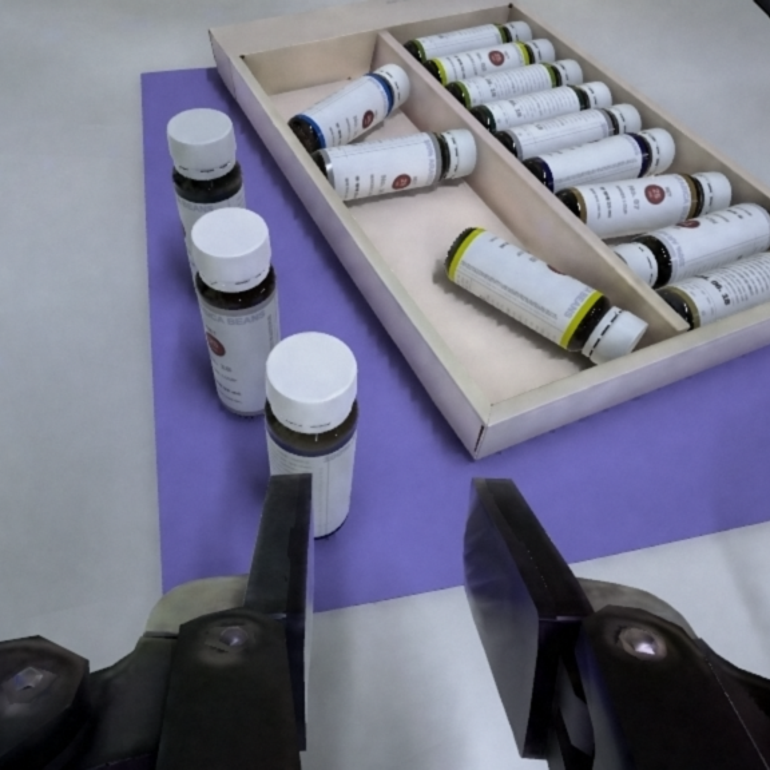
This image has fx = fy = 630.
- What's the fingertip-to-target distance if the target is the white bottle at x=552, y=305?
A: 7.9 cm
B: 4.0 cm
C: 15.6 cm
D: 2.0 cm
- C
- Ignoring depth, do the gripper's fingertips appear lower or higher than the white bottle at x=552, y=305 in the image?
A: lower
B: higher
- A
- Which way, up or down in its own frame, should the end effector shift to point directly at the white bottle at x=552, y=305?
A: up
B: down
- A
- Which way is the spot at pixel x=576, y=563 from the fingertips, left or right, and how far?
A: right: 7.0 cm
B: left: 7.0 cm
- A
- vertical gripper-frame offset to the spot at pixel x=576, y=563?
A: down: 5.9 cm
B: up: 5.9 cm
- A
